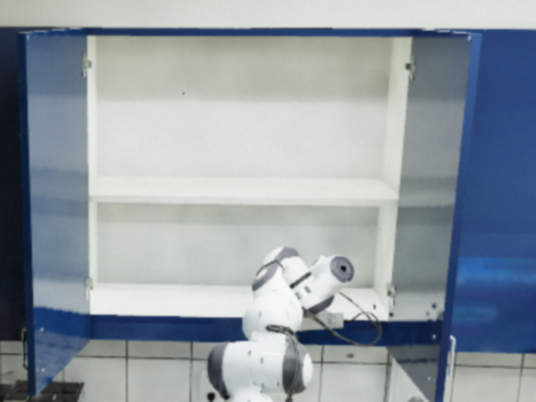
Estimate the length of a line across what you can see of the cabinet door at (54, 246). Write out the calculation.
Physical size ≈ 82.6 cm
Edge pixels: (51, 30), (57, 374)
Apparent size = √((57 - 51)² + (374 - 30)²) = 344 px
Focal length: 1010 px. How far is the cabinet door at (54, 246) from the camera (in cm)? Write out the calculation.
Depth = focal length · physical size / apparent size = 1010 · 82.6 / 344 = 242.5 cm
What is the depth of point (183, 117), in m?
2.938
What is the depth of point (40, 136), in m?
2.299
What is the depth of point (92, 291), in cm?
295.0
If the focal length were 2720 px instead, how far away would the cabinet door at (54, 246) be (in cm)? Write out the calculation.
Depth = focal length · physical size / apparent size = 2720 · 82.6 / 344 = 653.1 cm
